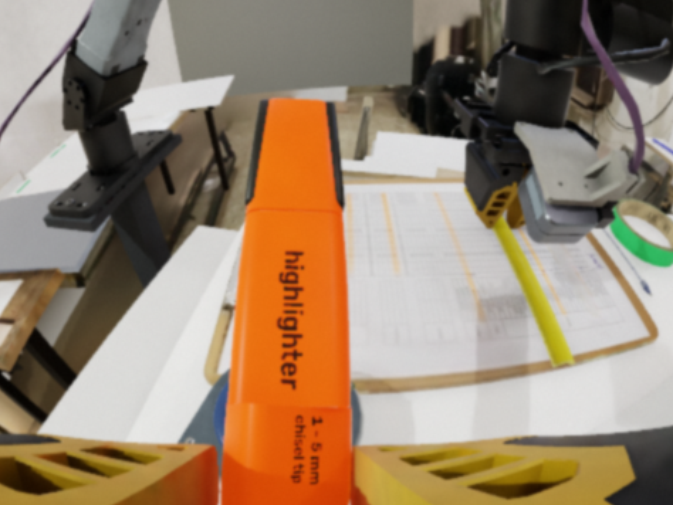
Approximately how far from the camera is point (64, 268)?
2.015 feet

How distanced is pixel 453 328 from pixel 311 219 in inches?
6.40

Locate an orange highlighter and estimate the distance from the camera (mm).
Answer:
(278, 335), 69 mm

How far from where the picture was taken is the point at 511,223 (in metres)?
0.28

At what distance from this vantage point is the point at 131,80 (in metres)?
0.29

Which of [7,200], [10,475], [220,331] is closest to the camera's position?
[10,475]

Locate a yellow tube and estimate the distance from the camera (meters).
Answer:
[520, 270], 0.242 meters

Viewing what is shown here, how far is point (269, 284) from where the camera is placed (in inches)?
2.88

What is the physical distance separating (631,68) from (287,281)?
26.1 centimetres

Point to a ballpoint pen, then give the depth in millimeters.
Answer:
[636,270], 231 millimeters

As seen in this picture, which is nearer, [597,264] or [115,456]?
[115,456]

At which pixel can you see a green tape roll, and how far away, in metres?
[659,220], 0.277 metres

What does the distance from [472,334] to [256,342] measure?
0.578 ft

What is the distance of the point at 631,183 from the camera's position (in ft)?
0.48

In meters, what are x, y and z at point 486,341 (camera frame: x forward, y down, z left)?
(0.203, 0.055, -0.093)

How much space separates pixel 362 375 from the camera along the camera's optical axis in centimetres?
19.0

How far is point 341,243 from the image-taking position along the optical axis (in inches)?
3.21

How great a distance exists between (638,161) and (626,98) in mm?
45

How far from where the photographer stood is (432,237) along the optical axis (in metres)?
0.28

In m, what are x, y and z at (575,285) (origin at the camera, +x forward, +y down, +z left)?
(0.232, 0.029, -0.184)

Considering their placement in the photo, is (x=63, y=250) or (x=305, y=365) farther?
(x=63, y=250)
